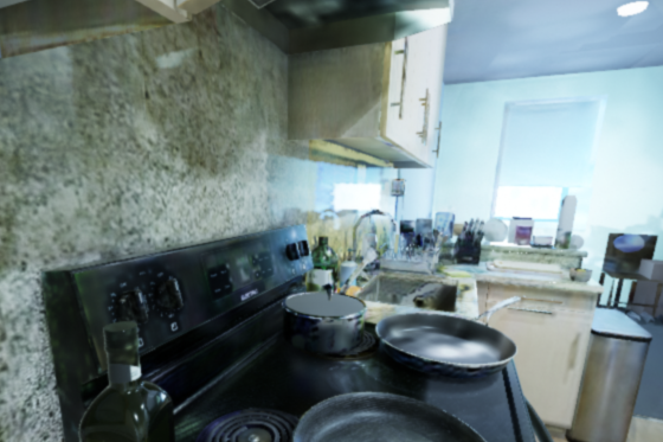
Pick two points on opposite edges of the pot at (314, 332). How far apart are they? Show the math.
Actual size ≈ 19.9 cm
Opposite edges: (283, 326), (363, 333)
Size in pixels = √((363 - 283)² + (333 - 326)²) = 80 px
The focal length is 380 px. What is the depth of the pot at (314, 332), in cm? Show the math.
Depth = focal length × actual size / size in pixels = 380 × 19.9 / 80 = 94.5 cm
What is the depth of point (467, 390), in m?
0.765
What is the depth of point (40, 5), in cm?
39.8
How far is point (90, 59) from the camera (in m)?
0.540
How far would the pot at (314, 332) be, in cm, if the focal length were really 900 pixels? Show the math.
Depth = focal length × actual size / size in pixels = 900 × 19.9 / 80 = 223.9 cm
